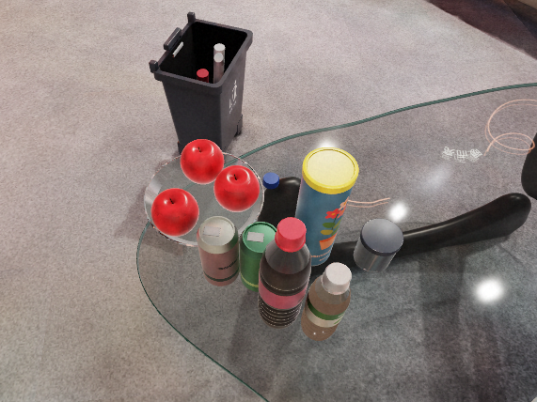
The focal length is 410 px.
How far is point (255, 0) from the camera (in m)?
1.80
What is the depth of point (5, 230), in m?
1.18
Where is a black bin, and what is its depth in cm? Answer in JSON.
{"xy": [191, 67], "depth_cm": 121.0}
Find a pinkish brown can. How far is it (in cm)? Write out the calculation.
Location: (222, 251)
Opposite edges: (199, 251), (238, 250)
Apparent size = √((238 − 199)² + (251 − 250)²) = 39 px
Actual size ≈ 5.4 cm
Distance = focal length × actual size ÷ apparent size = 410 × 5.4 ÷ 39 = 56.8 cm
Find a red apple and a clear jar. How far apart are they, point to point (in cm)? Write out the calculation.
Red apple: pixel (170, 212), depth ≈ 63.0 cm
Clear jar: pixel (374, 242), depth ≈ 59.8 cm
Gap in the image plane ≈ 30.3 cm
Depth gap = 63.0 − 59.8 = 3.2 cm
Total distance = √(gap in the image plane² + depth gap²) = √(30.3² + 3.2²) = 30.5 cm
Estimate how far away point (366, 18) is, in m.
1.70
